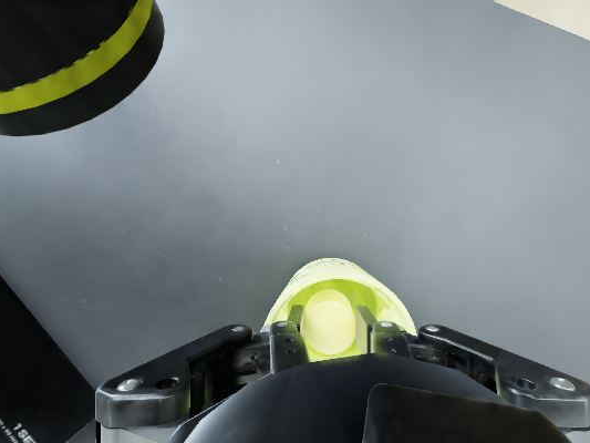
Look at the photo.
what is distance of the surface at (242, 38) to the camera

26.7 centimeters

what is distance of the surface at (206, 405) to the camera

10.5 centimeters

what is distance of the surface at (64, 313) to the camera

27.1 centimeters

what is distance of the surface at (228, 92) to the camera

26.6 centimeters

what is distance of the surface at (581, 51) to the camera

24.1 centimeters

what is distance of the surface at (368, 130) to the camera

25.5 centimeters

